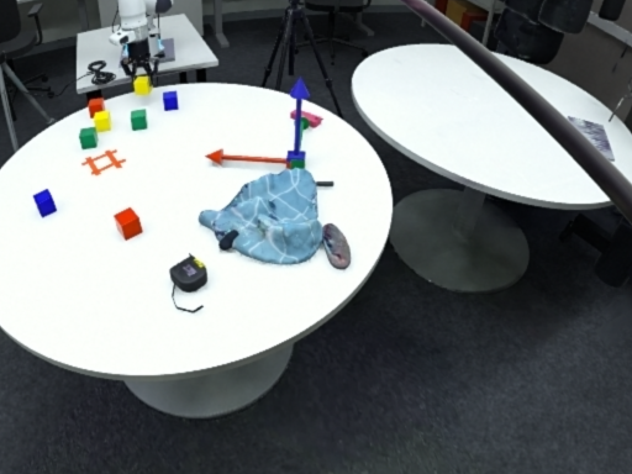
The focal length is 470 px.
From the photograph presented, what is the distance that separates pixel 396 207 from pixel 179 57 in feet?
4.142

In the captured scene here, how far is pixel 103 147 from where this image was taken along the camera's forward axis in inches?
52.39

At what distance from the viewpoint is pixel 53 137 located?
1366mm

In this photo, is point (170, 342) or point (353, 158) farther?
point (353, 158)

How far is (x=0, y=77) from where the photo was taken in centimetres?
150.9

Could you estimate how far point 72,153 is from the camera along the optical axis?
130.3 centimetres

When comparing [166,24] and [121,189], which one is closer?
[121,189]

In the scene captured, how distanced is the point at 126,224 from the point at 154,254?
10.0 centimetres

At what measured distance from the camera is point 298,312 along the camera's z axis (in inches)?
37.06

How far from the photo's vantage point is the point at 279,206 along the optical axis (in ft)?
3.697

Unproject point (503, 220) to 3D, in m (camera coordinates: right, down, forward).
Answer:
(0.968, -0.083, 2.303)

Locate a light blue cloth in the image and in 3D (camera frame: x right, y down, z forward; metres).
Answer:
(289, 198), at (-0.065, -0.095, 1.147)

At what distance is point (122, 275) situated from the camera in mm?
978

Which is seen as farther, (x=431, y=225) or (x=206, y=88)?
(x=431, y=225)

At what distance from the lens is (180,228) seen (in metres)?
1.095

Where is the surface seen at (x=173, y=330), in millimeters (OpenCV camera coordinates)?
(-282, 185, 889)

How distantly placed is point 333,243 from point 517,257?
139.4cm

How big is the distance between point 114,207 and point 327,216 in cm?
55.0
